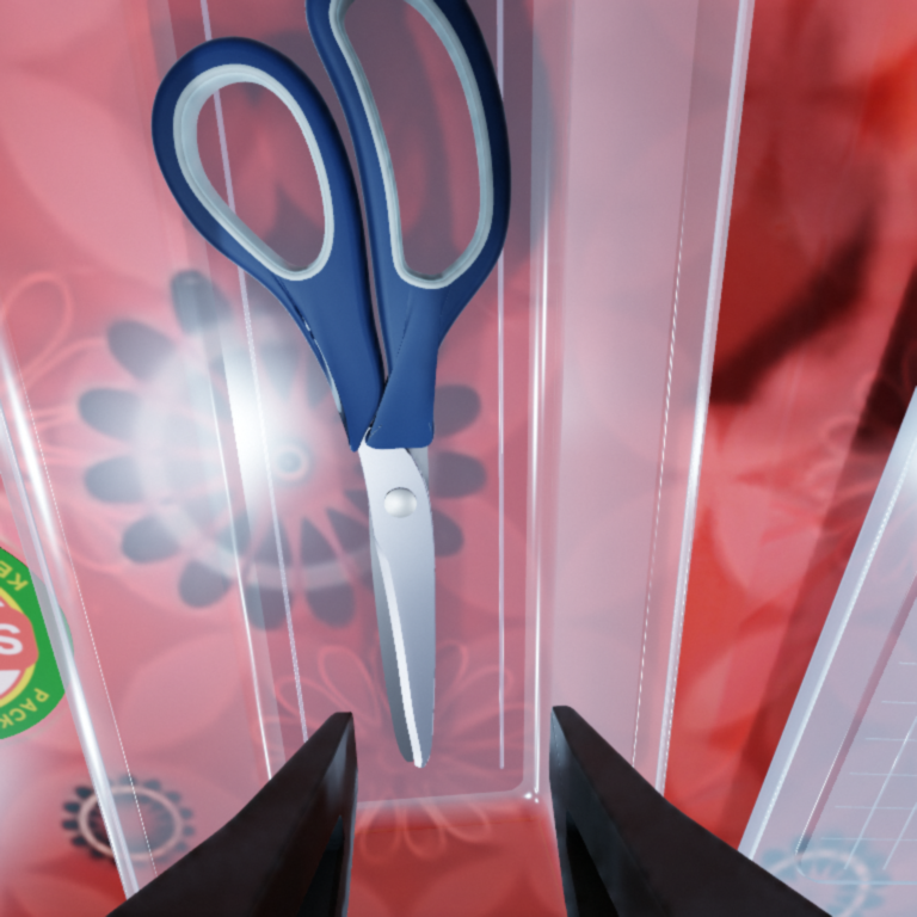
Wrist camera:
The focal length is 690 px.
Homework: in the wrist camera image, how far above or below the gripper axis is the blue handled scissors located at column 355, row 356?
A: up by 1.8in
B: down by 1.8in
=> A: up by 1.8in
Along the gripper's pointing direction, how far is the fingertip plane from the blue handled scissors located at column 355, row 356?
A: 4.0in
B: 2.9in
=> B: 2.9in
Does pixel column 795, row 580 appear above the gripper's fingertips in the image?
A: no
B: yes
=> B: yes
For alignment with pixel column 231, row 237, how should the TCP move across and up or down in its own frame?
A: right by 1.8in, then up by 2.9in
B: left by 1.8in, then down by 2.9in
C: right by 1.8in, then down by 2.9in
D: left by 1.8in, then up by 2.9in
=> D: left by 1.8in, then up by 2.9in
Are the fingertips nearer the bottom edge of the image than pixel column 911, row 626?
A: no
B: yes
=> B: yes
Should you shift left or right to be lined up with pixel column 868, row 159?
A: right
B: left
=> A: right
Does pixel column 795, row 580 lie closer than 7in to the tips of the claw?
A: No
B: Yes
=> B: Yes
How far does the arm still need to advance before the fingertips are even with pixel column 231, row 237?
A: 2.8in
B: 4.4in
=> A: 2.8in
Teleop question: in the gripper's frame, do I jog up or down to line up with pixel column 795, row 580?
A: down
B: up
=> A: down
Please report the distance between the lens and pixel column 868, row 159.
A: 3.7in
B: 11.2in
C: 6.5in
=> C: 6.5in
